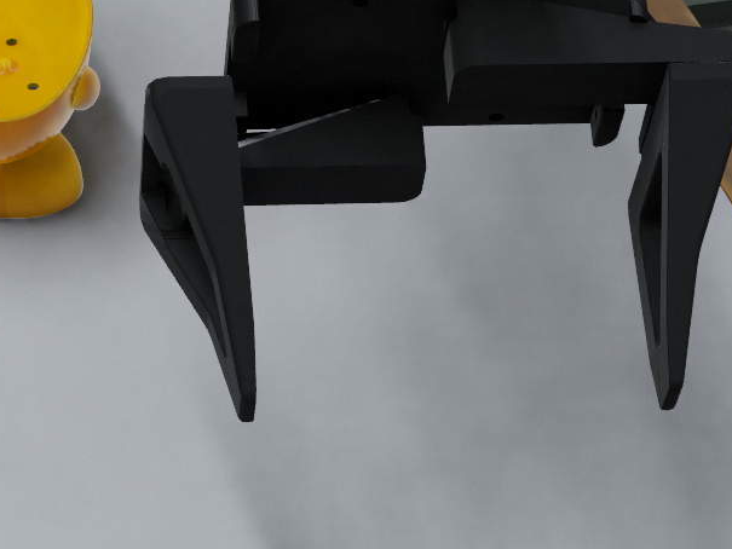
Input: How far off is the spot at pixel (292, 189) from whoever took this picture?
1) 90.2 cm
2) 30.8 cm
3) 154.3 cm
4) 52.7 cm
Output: 1
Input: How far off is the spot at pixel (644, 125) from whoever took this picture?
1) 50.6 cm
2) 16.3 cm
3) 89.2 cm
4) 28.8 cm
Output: 3
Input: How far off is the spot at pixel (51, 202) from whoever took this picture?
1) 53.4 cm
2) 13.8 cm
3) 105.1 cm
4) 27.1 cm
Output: 3
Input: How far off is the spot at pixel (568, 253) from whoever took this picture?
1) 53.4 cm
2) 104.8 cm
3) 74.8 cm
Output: 2
